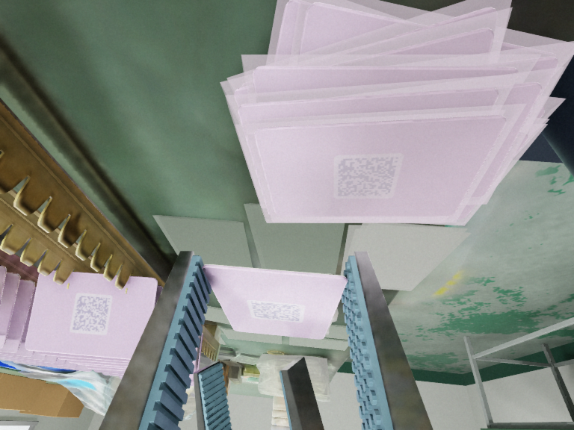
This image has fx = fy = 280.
**How far into the scene is the spot at pixel (218,72), counting from the camera?**
11.1 cm from the camera.

**How much more depth does the purple card @ (255,304) have than the spot at pixel (151,30)?**
My estimate is 2.7 cm.

**From where this photo was taken, how far away is the spot at pixel (572,76)?**
Maybe 40.7 cm.

**Please tell me the depth of the spot at pixel (72,228) as seen from the camera.**
I'd estimate 14.5 cm.

